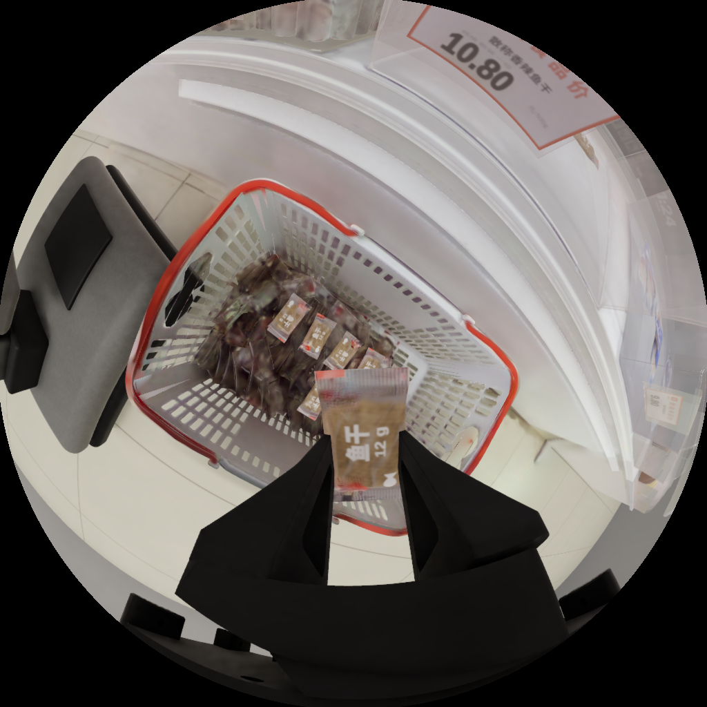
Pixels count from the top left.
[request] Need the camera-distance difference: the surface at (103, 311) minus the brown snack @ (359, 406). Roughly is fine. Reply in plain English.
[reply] Something like 5 inches.
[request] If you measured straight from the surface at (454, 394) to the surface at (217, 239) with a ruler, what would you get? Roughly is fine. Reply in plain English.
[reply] Around 18 inches, point to point.
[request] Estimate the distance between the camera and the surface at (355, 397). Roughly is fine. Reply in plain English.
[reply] Looks like 4 inches.
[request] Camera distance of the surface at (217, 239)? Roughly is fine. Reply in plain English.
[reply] The depth is 10 inches.
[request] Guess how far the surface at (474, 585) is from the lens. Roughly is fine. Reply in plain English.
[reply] Around 1 inch.
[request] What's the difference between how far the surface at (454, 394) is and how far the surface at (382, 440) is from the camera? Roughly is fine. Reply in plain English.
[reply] by 13 inches
